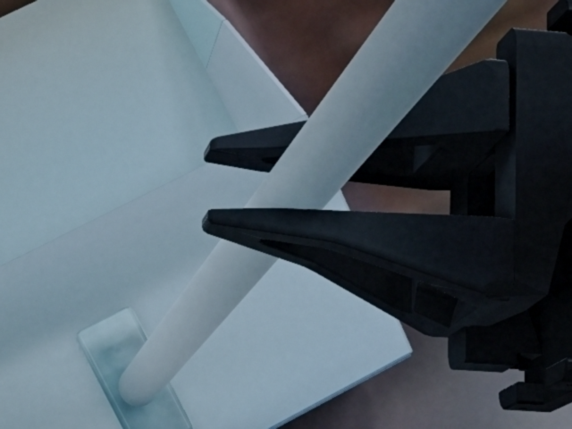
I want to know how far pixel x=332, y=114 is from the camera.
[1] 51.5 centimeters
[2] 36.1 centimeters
1

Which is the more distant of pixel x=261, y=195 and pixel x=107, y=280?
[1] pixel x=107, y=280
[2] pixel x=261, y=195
1

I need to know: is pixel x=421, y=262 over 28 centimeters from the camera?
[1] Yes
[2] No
1

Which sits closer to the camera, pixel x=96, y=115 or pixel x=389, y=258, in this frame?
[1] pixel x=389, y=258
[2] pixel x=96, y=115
1

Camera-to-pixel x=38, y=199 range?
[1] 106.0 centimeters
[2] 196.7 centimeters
1

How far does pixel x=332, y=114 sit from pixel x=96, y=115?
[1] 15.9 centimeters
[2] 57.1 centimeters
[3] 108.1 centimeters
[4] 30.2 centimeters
2

